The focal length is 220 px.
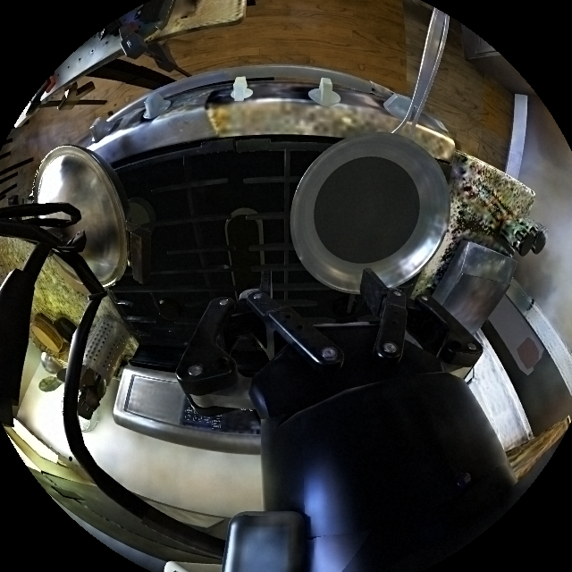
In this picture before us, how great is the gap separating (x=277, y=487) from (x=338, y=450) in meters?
0.019

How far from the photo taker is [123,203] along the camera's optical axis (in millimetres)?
229

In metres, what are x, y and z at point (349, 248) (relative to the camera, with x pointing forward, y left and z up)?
(0.358, -0.108, 0.065)

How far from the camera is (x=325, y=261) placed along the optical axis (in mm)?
367

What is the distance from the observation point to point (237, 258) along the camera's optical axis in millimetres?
402

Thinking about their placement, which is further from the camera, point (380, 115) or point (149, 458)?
point (149, 458)

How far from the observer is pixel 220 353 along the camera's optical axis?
8.0 cm

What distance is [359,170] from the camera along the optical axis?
275 mm

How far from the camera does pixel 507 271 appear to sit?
1.270ft

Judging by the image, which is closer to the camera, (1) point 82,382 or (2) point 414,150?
(2) point 414,150

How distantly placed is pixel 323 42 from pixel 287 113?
1.127 metres

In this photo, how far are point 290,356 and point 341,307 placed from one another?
426 millimetres

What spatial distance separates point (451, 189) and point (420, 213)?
11.5 centimetres

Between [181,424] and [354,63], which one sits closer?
[181,424]

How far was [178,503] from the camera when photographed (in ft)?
1.004

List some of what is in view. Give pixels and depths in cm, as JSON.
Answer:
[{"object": "frying pan", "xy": [360, 197], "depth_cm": 30.2}, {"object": "silver utensil holder", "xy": [117, 328], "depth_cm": 50.4}, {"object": "black stovetop", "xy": [187, 154], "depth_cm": 26.0}]

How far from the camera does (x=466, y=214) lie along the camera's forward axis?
344 mm

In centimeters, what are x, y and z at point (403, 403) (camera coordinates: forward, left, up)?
(3.6, -2.4, -2.4)
